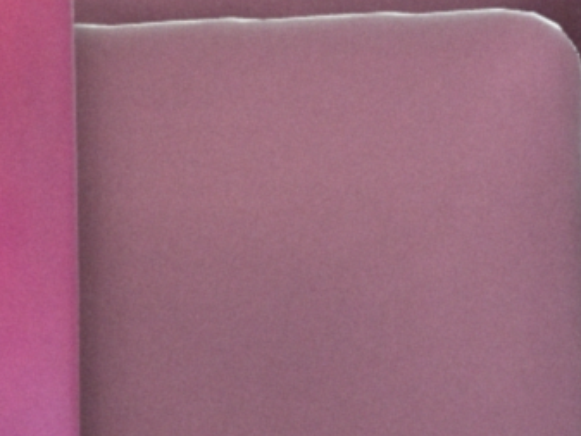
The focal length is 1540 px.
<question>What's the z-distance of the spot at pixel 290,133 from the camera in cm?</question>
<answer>15.1</answer>
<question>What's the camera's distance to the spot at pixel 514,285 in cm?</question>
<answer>15.2</answer>
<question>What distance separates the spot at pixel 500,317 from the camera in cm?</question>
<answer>15.1</answer>
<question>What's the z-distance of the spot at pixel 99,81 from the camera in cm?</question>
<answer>15.6</answer>
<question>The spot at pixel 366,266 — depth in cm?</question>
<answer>14.9</answer>
